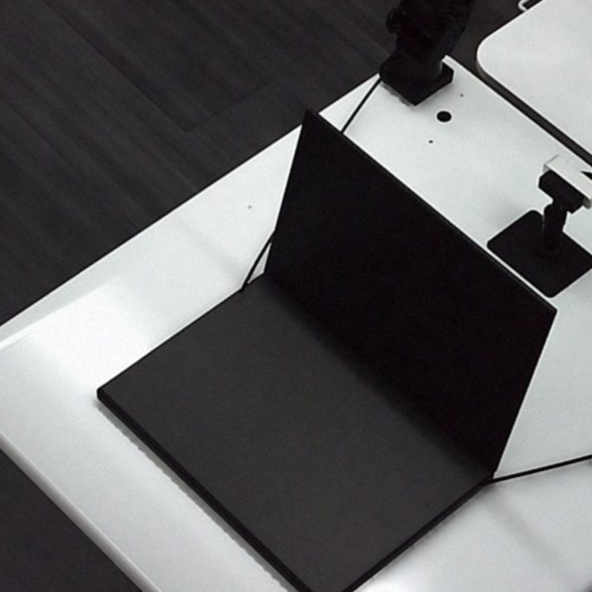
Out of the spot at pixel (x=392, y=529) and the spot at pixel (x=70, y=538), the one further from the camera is the spot at pixel (x=70, y=538).
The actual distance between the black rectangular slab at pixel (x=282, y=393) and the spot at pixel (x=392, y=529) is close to 0.2 m.
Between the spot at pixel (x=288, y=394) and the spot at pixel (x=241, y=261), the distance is 0.2 m.
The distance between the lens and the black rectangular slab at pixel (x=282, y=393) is 2.7 m.
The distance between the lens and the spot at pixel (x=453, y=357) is 2.6 m.
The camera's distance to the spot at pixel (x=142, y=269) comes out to 2.8 m.
